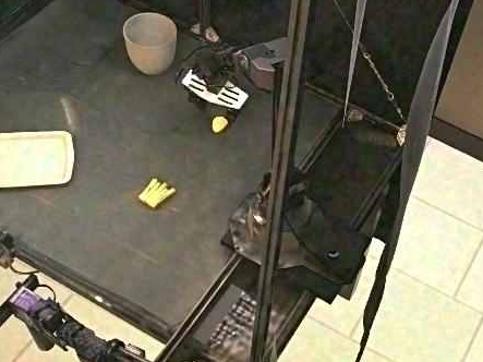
1. Judging by the image, how wide do you think the round open container at (149, 45) is in meters?
0.12
2. Need depth of the round open container at (149, 45) from the camera. (Unit: meters)
1.93
3. Distance between the round open container at (149, 45) and the tray at (34, 158) please
(Unit: meters)
0.43
